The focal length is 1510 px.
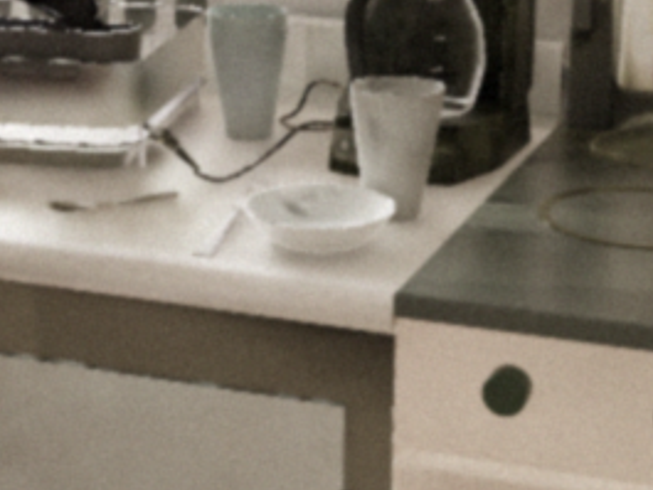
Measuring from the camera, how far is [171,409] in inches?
54.23

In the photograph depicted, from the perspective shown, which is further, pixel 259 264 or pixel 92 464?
pixel 92 464

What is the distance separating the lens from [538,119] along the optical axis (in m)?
1.805

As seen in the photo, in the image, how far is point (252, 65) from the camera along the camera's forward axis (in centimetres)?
166.8

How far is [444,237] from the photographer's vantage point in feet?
4.561

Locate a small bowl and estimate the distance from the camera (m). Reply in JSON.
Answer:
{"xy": [309, 208], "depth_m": 1.421}

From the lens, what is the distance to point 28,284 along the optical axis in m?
1.392

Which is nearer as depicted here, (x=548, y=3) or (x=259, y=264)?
(x=259, y=264)

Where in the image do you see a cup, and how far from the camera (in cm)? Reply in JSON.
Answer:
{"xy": [383, 144], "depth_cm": 139.1}

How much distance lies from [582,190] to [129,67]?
46.7 centimetres

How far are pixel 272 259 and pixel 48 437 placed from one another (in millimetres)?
289

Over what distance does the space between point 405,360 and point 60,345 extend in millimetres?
341

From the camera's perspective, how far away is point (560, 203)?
4.806 feet

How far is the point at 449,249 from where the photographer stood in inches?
52.20

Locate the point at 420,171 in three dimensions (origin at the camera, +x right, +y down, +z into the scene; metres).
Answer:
(0.087, -0.069, 1.412)

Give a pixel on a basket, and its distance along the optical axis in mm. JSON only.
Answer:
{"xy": [30, 55], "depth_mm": 1534}

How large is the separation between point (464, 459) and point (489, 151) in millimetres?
447

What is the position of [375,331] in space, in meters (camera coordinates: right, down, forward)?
(0.041, 0.072, 1.262)

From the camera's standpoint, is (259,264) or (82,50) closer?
(259,264)

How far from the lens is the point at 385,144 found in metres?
1.391
